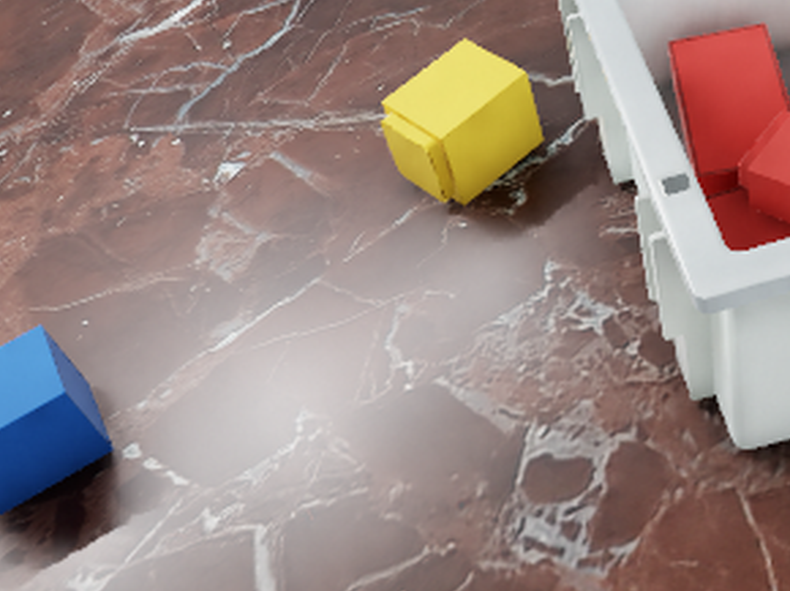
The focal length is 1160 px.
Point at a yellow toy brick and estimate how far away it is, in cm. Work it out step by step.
Location: (448, 142)
Edges: (400, 171), (525, 71)
Apparent span = sqrt((525 - 400)^2 + (171 - 71)^2) = 160 px
Actual span ≈ 5.5 cm
Depth = focal length * actual span / apparent span = 1160 * 5.5 / 160 = 39.9 cm
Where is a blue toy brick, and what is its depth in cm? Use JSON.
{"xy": [20, 439], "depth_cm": 33.8}
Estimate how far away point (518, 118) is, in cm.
39.1
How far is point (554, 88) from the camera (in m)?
0.42
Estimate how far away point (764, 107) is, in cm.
35.4
